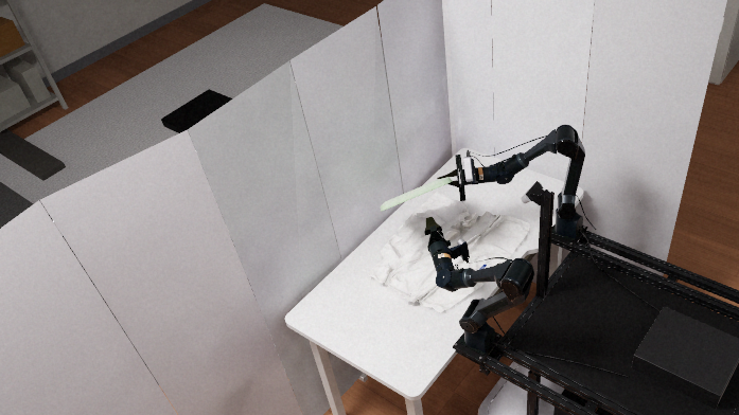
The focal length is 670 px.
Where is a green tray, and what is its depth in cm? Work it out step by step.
Position in the image: (440, 182)
Edges: (380, 207), (450, 178)
Apparent size = sqrt((450 - 380)^2 + (207 - 178)^2) = 76 px
Real size: about 24.9 cm
Distance = focal length * real size / apparent size = 670 * 24.9 / 76 = 219.5 cm
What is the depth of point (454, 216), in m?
2.70
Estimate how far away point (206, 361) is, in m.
2.29
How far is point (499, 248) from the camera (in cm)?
254.7
